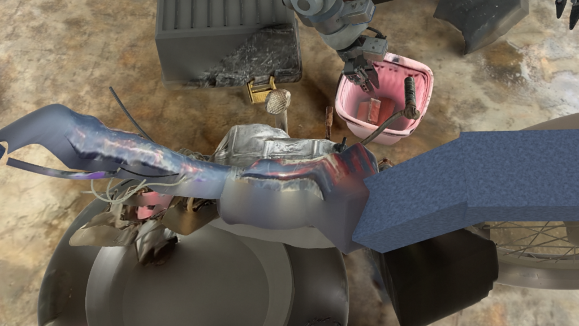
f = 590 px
depth reading for the motorcycle assembly near (325, 202) - 79 cm
which farther the surface at (342, 44) vs the surface at (290, 143) - the surface at (342, 44)
dist the motorcycle assembly near (325, 202) to the surface at (296, 47) - 70 cm
distance from camera to the surface at (275, 189) - 82 cm
the surface at (275, 189) distance from the surface at (342, 44) - 48 cm
camera range to the surface at (356, 187) - 79 cm
depth of the surface at (296, 47) - 141 cm
line length the surface at (356, 187) to the surface at (161, 3) - 84 cm
